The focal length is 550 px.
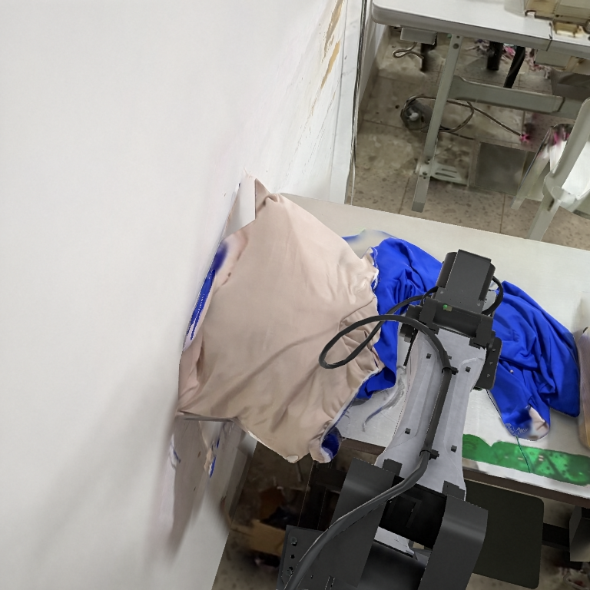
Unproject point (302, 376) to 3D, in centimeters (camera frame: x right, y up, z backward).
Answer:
(1.1, -11.8, -78.7)

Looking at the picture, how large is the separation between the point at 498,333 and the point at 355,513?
670 millimetres

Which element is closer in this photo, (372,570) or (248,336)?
(372,570)

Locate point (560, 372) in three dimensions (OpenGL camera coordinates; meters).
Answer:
(0.420, -0.122, -0.864)

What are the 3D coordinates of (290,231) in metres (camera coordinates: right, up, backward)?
(-0.007, 0.098, -0.846)

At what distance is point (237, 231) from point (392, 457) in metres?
0.526

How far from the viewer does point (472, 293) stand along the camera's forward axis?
577mm

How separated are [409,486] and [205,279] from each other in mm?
524

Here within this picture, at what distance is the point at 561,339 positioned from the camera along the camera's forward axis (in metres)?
0.904

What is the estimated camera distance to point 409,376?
49.7 cm

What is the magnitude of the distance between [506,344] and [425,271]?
7.81 inches

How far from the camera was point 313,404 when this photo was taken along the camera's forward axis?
0.790 metres

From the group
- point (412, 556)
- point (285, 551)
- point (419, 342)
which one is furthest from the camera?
point (285, 551)

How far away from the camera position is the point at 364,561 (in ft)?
1.149

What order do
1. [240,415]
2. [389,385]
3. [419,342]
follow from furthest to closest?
[389,385] → [240,415] → [419,342]

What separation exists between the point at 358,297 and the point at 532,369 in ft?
1.036

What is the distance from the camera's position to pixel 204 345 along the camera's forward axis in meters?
0.783

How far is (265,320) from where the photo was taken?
2.597 ft

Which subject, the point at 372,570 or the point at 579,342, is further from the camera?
the point at 579,342

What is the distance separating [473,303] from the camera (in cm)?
57.5

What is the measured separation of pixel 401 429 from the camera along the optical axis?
1.310 feet

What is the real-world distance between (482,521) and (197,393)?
0.529 m

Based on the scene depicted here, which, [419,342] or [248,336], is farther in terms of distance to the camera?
[248,336]
